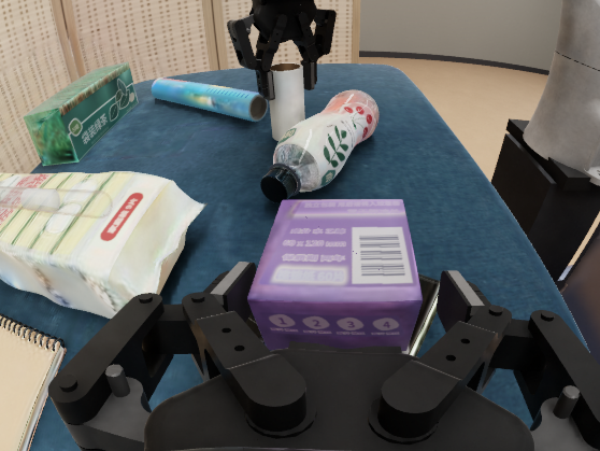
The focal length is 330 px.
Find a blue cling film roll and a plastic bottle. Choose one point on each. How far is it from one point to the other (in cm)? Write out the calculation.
Blue cling film roll: pixel (226, 99), depth ≈ 46.8 cm
Plastic bottle: pixel (351, 115), depth ≈ 36.0 cm
Gap across the image ≈ 19.5 cm
Depth gap = 46.8 - 36.0 = 10.8 cm
Total distance = sqrt(gap across the image^2 + depth gap^2) = sqrt(19.5^2 + 10.8^2) = 22.3 cm
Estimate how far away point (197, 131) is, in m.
0.459
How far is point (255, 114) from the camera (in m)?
0.481
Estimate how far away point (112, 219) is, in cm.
19.6
